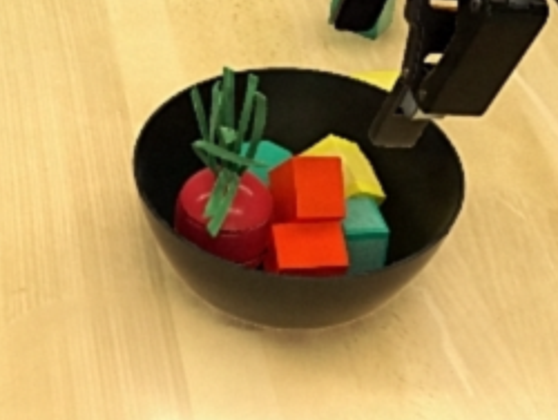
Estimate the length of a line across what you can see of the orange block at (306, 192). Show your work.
Actual size ≈ 3.4 cm
Opposite edges: (306, 156), (306, 223)
Apparent size = 223 − 156 = 67 px
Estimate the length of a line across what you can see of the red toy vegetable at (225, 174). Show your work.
Actual size ≈ 7.3 cm
Opposite edges: (220, 80), (228, 229)
Apparent size = √((228 − 220)² + (229 − 80)²) = 149 px
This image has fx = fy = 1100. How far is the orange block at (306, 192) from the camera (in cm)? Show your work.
Depth = focal length × actual size / apparent size = 1100 × 3.4 / 67 = 55.8 cm
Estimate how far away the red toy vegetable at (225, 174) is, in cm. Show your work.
Depth = focal length × actual size / apparent size = 1100 × 7.3 / 149 = 53.9 cm
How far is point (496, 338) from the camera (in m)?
0.578
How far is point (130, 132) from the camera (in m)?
0.682
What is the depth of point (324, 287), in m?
0.513
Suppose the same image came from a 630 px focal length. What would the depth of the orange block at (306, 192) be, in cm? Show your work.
Depth = focal length × actual size / apparent size = 630 × 3.4 / 67 = 32.0 cm
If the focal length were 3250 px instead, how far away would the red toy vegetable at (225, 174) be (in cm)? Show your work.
Depth = focal length × actual size / apparent size = 3250 × 7.3 / 149 = 159.2 cm
